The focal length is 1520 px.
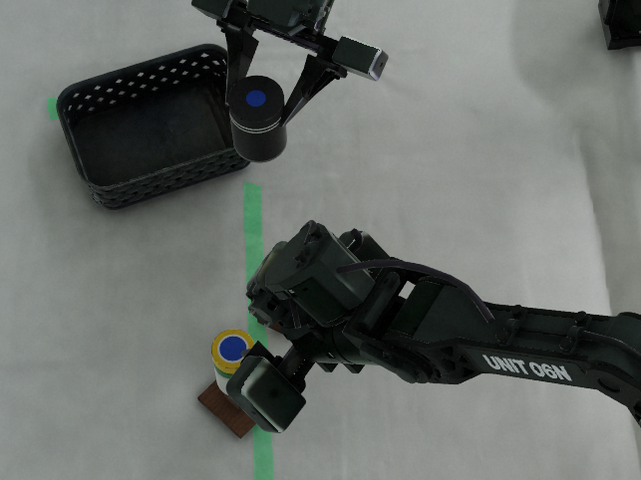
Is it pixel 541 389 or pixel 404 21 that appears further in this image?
pixel 404 21

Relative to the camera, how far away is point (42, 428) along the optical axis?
1.498 m

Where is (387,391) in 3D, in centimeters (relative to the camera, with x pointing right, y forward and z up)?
(6.7, 151.3, -15.1)

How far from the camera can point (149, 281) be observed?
157.3cm

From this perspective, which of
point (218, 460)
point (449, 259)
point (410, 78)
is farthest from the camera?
point (410, 78)

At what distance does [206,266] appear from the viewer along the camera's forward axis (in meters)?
1.580

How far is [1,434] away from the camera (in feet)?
4.906

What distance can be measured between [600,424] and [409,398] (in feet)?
0.622

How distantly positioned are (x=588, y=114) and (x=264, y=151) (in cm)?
40.3

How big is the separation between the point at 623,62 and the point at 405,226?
28.9 centimetres

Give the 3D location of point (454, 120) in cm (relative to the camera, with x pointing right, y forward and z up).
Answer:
(14.7, 166.2, 13.2)

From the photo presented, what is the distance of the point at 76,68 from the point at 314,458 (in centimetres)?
53.4

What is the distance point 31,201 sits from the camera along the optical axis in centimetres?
161.9

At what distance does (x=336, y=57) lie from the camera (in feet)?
4.476

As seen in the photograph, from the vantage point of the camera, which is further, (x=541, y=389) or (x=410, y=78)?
(x=410, y=78)

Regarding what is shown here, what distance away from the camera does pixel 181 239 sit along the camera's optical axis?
1.596m

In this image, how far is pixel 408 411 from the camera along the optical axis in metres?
1.503
